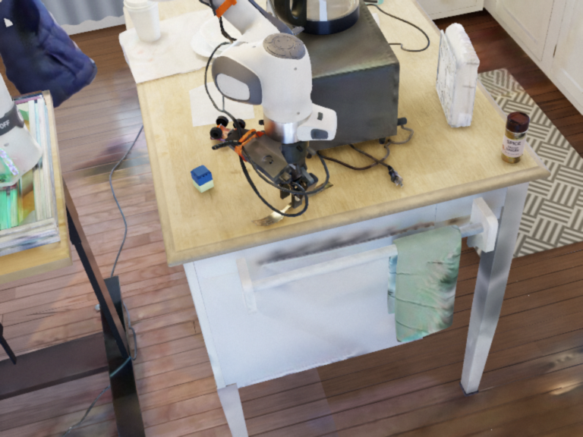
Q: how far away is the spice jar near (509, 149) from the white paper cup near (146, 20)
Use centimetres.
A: Approx. 99 centimeters.
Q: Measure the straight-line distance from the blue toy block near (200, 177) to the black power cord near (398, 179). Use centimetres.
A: Approx. 41 centimeters.
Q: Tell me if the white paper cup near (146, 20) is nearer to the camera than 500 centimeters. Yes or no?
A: Yes.
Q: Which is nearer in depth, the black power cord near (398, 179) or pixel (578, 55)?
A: The black power cord near (398, 179).
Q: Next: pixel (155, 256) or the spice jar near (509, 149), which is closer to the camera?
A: The spice jar near (509, 149).
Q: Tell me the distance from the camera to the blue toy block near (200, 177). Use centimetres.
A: Approx. 145 centimeters.
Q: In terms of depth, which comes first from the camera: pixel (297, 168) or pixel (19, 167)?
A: Pixel (297, 168).
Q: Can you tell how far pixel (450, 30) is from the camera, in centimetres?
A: Approx. 153 centimeters.
